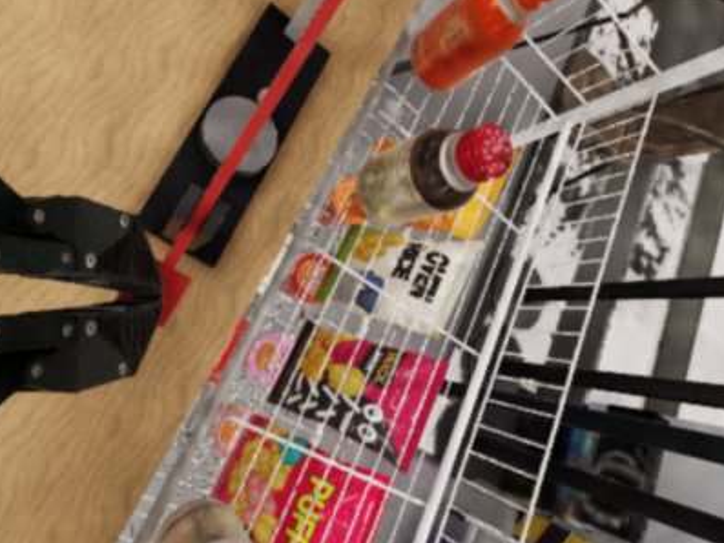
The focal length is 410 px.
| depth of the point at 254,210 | 265 mm |
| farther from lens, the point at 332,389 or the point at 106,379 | the point at 332,389 |
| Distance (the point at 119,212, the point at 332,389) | 433 mm |
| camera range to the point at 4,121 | 194 mm |
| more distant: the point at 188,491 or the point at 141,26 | the point at 188,491 |
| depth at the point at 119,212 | 137 mm |
